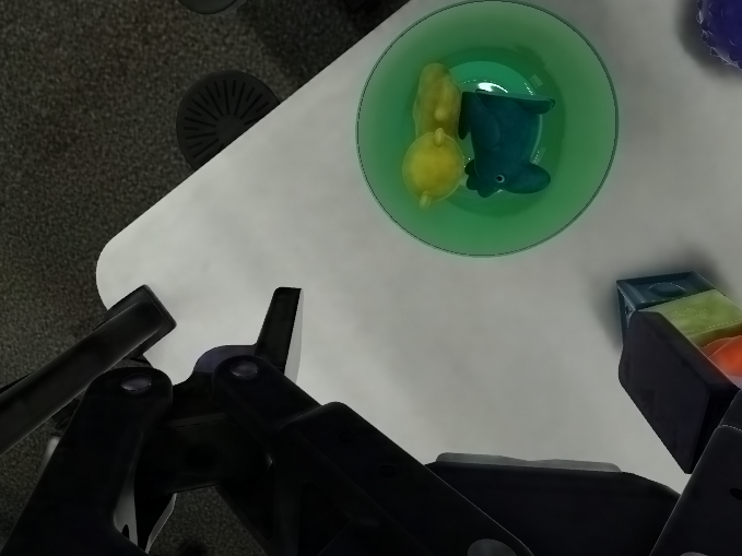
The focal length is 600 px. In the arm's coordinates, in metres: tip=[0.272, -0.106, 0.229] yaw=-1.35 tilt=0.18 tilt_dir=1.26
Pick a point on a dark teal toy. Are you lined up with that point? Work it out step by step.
Dark teal toy: at (497, 139)
Where the gripper would land: (455, 186)
Gap right in the image ≈ 0.023 m
Gap up in the image ≈ 0.031 m
Image right, in the arm's axes = (cos(yaw), sin(yaw)) = (cos(-1.35), sin(-1.35)) = (0.219, -0.976)
Image up, in the arm's axes = (-sin(yaw), cos(yaw)) = (0.976, 0.219)
Move = gap right * image right + gap up * image up = 0.023 * (0.219, -0.976) + 0.031 * (0.976, 0.219) = (0.035, -0.016) m
Goal = tip + move = (0.272, -0.106) + (0.035, -0.016) = (0.307, -0.122) m
Length of the move = sqrt(0.035^2 + (-0.016)^2) = 0.038 m
Lined up (within 0.02 m)? 0.038 >= 0.02, so no
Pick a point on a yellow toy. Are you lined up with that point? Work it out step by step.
Yellow toy: at (431, 154)
Where the gripper would land: (455, 186)
Gap right in the image ≈ -0.017 m
Gap up in the image ≈ 0.020 m
Image right, in the arm's axes = (cos(yaw), sin(yaw)) = (cos(-1.35), sin(-1.35)) = (0.219, -0.976)
Image up, in the arm's axes = (-sin(yaw), cos(yaw)) = (0.976, 0.219)
Move = gap right * image right + gap up * image up = -0.017 * (0.219, -0.976) + 0.020 * (0.976, 0.219) = (0.016, 0.021) m
Goal = tip + move = (0.272, -0.106) + (0.016, 0.021) = (0.288, -0.085) m
Length of the move = sqrt(0.016^2 + 0.021^2) = 0.026 m
Lined up (within 0.02 m)? 0.026 >= 0.02, so no
